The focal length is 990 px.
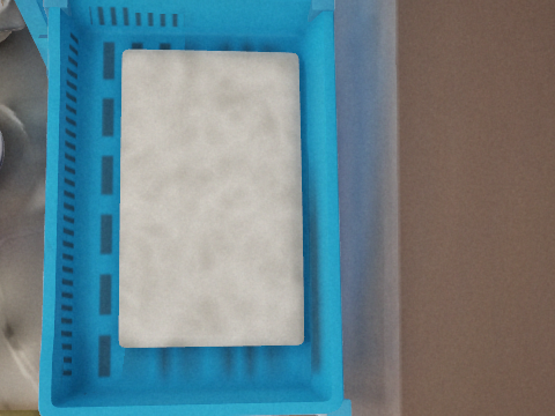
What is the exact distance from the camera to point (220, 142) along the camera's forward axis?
0.688 metres

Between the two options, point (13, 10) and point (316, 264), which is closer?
point (316, 264)

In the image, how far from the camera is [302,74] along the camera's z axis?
2.374ft

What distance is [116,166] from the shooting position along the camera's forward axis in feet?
2.306

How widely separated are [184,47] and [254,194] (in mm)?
126

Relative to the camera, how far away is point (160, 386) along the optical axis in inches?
26.63

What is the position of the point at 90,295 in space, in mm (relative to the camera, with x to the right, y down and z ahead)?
(-128, 60, 686)

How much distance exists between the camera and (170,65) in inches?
27.51

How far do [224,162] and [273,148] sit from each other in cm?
3.6

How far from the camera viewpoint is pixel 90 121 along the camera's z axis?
0.707 meters

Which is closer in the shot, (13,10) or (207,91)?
(207,91)

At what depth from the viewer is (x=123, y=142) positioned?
689 millimetres

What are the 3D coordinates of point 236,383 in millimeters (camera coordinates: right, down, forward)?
(-28, 121, 683)

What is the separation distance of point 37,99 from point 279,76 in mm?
376

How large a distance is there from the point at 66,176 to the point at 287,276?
16.5 cm

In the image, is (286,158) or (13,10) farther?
(13,10)

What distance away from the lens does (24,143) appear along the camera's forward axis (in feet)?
3.234

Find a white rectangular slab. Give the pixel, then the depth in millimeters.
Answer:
[202,247], 674 millimeters
